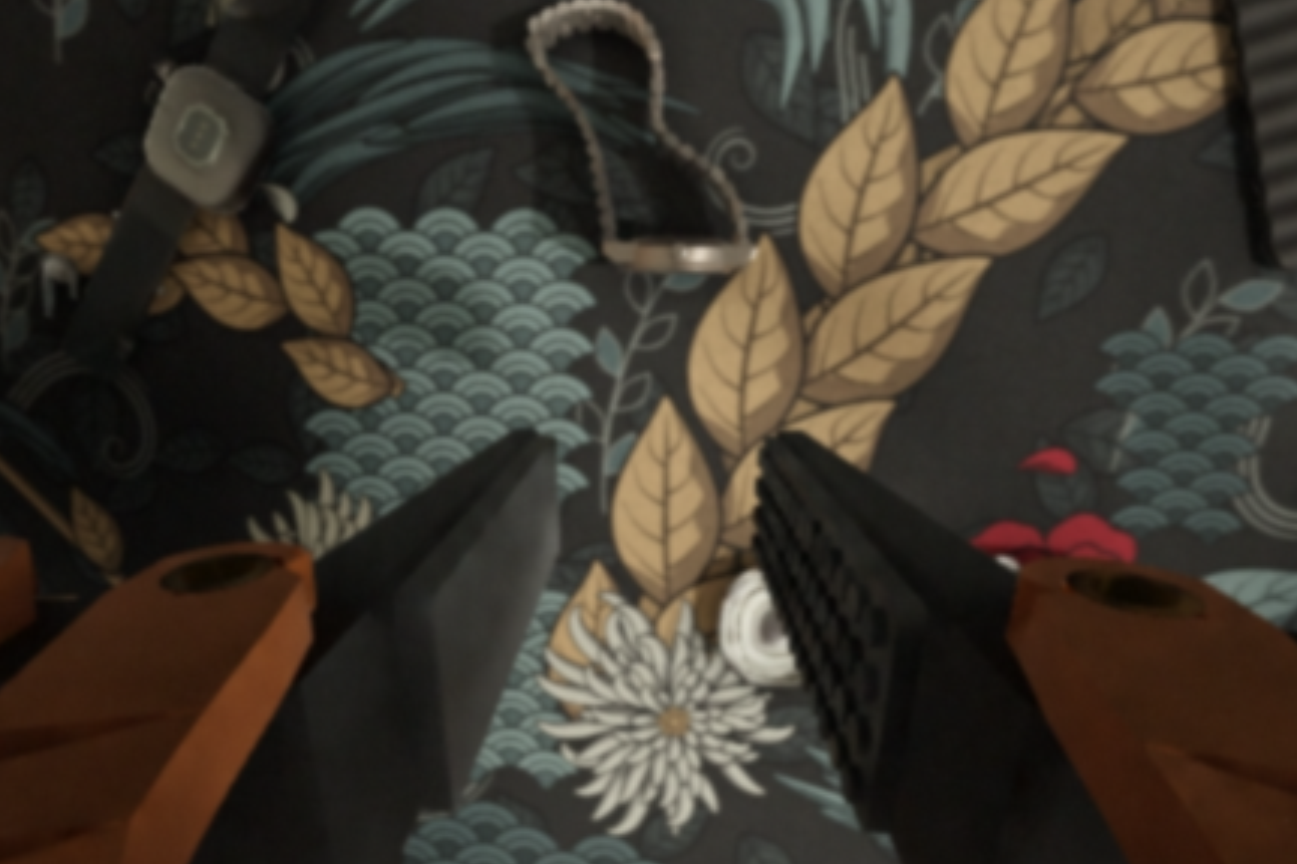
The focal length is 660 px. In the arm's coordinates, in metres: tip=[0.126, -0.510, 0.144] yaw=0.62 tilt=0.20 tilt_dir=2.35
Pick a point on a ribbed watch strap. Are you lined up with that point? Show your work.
Ribbed watch strap: pixel (1292, 43)
Where the gripper would land: (664, 471)
Offset right in the image ≈ 0.148 m
Offset up in the image ≈ 0.103 m
Image right, in the arm's axes = (cos(yaw), sin(yaw)) = (cos(0.62), sin(0.62)) = (0.814, 0.581)
Image up, in the arm's axes = (-sin(yaw), cos(yaw)) = (-0.581, 0.814)
Move = offset right × image right + offset up × image up = 0.148 × (0.814, 0.581) + 0.103 × (-0.581, 0.814) = (0.061, 0.170) m
New position = tip + move = (0.126, -0.510) + (0.061, 0.170) = (0.187, -0.340) m
Distance to move = √(0.061² + 0.170²) = 0.181 m
Lined up (within 0.02 m)? 0.181 ≥ 0.02, so no
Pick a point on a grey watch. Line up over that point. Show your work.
Grey watch: pixel (188, 167)
Where the gripper would land: (664, 471)
Offset right in the image ≈ -0.134 m
Offset up in the image ≈ 0.084 m
Image right, in the arm's axes = (cos(yaw), sin(yaw)) = (cos(0.62), sin(0.62)) = (0.814, 0.581)
Image up, in the arm's axes = (-sin(yaw), cos(yaw)) = (-0.581, 0.814)
Move = offset right × image right + offset up × image up = -0.134 × (0.814, 0.581) + 0.084 × (-0.581, 0.814) = (-0.158, -0.009) m
New position = tip + move = (0.126, -0.510) + (-0.158, -0.009) = (-0.032, -0.519) m
Distance to move = √((-0.158)² + (-0.009)²) = 0.158 m
Lined up before the move (within 0.02 m)? 0.158 ≥ 0.02, so no
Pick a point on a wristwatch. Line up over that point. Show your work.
Wristwatch: pixel (600, 10)
Where the gripper would land: (664, 471)
Offset right in the image ≈ -0.018 m
Offset up in the image ≈ 0.115 m
Image right, in the arm's axes = (cos(yaw), sin(yaw)) = (cos(0.62), sin(0.62)) = (0.814, 0.581)
Image up, in the arm's axes = (-sin(yaw), cos(yaw)) = (-0.581, 0.814)
Move = offset right × image right + offset up × image up = -0.018 × (0.814, 0.581) + 0.115 × (-0.581, 0.814) = (-0.081, 0.083) m
New position = tip + move = (0.126, -0.510) + (-0.081, 0.083) = (0.045, -0.427) m
Distance to move = √((-0.081)² + 0.083²) = 0.116 m
Lined up before the move (within 0.02 m)? 0.116 ≥ 0.02, so no
